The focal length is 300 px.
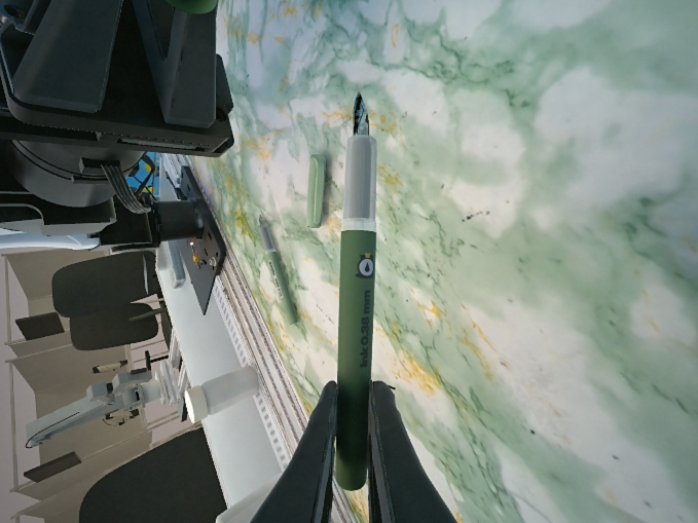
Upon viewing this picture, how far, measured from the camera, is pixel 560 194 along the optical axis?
12.8 centimetres

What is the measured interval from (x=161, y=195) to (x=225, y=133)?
2.326 ft

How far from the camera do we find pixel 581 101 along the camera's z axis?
11.8cm

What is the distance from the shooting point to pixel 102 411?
2.820ft

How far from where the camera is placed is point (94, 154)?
134 millimetres

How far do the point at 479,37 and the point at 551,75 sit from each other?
1.60 inches

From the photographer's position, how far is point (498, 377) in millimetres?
161

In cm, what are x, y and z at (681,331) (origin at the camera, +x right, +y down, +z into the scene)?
(11.8, 2.5, 10.9)

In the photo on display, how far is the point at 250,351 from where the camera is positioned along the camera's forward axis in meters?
0.42

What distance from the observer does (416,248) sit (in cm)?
18.7

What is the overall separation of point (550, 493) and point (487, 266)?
0.381 feet

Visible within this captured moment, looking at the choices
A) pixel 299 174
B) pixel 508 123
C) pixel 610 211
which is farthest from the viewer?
pixel 299 174

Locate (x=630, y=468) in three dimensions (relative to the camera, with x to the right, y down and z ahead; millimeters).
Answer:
(116, 85, 126)

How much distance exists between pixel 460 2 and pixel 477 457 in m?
0.25

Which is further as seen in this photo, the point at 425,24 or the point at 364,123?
the point at 425,24

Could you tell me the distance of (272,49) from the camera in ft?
0.88
